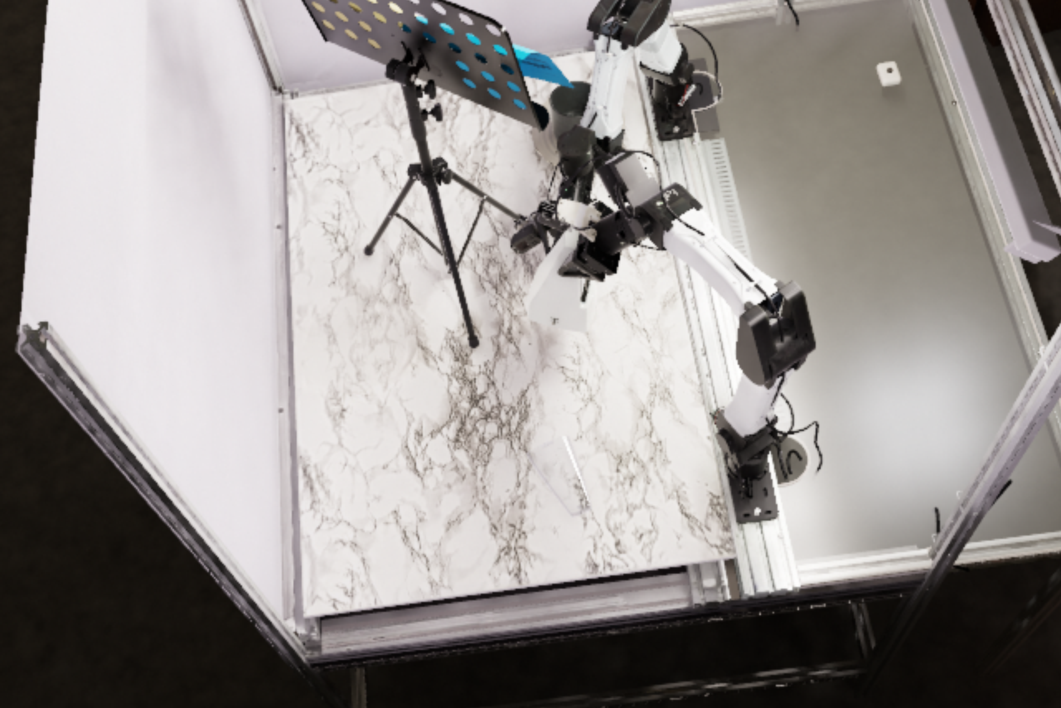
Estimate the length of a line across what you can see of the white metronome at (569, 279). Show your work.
Real size ≈ 10.0 cm
Endpoints: (537, 271), (596, 286)
Size in the image = √((596 − 537)² + (286 − 271)²) = 61 px
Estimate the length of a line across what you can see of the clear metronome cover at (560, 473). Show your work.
Real size ≈ 14.1 cm
Endpoints: (545, 442), (581, 514)
Size in the image = √((581 − 545)² + (514 − 442)²) = 80 px
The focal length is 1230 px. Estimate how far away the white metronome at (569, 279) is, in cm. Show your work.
Distance = focal length × real size ÷ size in the image = 1230 × 10.0 ÷ 61 = 201.6 cm
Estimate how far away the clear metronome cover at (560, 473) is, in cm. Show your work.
Distance = focal length × real size ÷ size in the image = 1230 × 14.1 ÷ 80 = 216.8 cm
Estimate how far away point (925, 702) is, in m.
2.58
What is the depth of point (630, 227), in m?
1.80
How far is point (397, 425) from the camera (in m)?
2.13
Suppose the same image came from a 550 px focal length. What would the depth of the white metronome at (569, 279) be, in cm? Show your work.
Distance = focal length × real size ÷ size in the image = 550 × 10.0 ÷ 61 = 90.2 cm
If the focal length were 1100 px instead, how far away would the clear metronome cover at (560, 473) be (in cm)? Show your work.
Distance = focal length × real size ÷ size in the image = 1100 × 14.1 ÷ 80 = 193.9 cm
